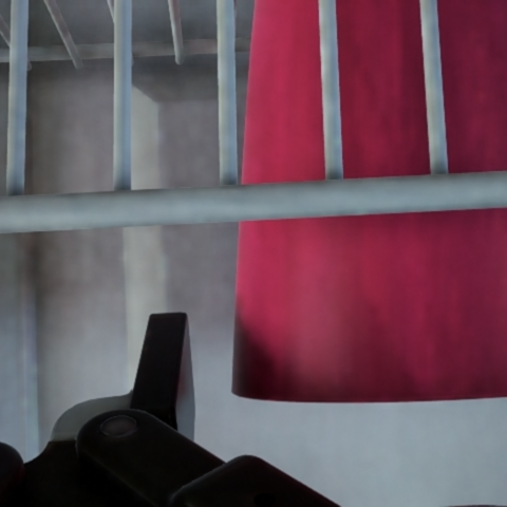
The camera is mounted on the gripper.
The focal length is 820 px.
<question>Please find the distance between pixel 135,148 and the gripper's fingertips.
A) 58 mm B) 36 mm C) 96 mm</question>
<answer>C</answer>
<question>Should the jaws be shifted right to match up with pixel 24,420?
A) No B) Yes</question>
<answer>A</answer>
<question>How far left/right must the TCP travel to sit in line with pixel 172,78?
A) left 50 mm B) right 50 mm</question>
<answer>A</answer>
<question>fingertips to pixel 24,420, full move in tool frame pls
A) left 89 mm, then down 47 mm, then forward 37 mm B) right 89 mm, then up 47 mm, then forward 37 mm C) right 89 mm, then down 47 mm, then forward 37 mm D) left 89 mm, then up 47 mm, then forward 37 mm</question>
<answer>A</answer>
